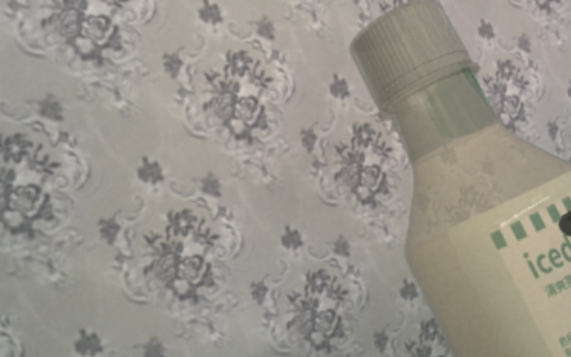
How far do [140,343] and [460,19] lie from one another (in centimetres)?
26.4

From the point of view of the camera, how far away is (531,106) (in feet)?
1.32

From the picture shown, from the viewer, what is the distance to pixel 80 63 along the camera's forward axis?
0.935 ft

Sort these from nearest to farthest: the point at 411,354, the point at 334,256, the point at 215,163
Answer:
the point at 215,163 < the point at 334,256 < the point at 411,354

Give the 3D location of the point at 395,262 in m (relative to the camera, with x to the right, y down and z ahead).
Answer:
(0.066, 0.050, 0.366)

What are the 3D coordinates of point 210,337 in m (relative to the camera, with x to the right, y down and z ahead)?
(-0.039, 0.083, 0.321)

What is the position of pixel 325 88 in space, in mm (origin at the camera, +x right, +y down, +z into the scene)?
(22, -50, 339)

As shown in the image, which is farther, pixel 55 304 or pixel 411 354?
pixel 411 354

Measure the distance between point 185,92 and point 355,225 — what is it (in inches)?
4.87

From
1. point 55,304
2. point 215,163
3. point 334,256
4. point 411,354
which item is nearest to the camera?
point 55,304

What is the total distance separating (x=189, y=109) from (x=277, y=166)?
0.188 ft

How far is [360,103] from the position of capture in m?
0.35

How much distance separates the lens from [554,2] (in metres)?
0.41

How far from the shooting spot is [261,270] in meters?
0.33

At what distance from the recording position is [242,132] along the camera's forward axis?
1.052ft

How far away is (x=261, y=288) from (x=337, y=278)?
47mm

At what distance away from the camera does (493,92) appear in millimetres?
389

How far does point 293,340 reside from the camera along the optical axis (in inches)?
13.43

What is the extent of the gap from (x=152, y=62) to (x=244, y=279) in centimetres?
12.2

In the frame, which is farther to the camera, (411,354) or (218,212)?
(411,354)

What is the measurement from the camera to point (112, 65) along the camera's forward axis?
0.955 feet

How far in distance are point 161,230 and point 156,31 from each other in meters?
0.10
